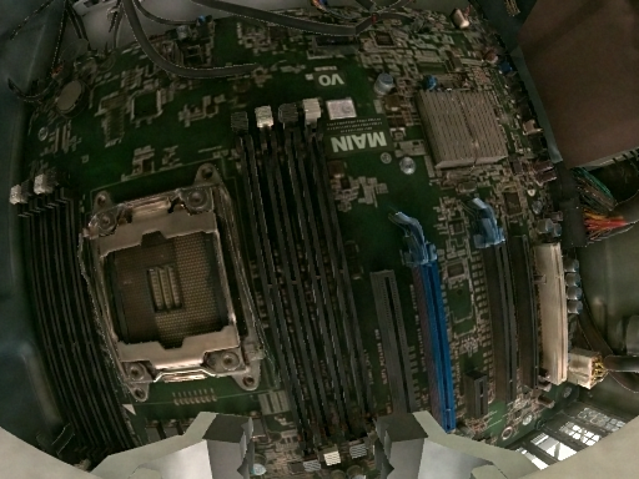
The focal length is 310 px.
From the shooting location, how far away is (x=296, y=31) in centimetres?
14.1

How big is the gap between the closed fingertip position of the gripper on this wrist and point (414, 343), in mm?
74

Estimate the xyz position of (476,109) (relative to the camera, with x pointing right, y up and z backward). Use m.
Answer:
(0.084, 0.070, -0.139)

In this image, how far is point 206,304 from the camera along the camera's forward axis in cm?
12.3

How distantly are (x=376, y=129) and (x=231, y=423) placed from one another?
5.31 inches

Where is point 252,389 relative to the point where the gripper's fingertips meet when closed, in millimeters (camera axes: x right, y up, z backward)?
(-28, -9, -45)

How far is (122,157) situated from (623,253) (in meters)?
0.278

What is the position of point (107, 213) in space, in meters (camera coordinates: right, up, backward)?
(-0.096, 0.012, -0.116)

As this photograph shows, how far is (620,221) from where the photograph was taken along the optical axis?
106 mm

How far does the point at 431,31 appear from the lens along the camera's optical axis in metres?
0.152

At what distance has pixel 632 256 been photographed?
0.110m

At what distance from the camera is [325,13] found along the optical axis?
13.8cm

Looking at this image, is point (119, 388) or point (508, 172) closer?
point (119, 388)

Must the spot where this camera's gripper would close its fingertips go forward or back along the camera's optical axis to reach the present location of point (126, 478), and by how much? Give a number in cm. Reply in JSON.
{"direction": "back", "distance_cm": 4.1}

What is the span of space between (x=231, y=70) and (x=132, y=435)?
19.1 centimetres

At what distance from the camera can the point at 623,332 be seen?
116 mm

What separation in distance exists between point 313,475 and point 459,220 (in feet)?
0.492

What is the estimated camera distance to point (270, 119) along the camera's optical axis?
0.375ft

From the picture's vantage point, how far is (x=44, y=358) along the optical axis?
0.111m

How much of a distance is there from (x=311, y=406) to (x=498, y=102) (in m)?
0.198

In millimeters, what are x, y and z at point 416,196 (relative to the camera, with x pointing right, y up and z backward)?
(46, 21, -140)

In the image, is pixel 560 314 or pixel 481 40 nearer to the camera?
pixel 560 314

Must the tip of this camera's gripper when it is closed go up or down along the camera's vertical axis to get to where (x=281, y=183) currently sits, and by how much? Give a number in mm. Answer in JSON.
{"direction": "up", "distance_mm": 81}

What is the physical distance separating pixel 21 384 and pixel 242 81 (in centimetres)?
19.4
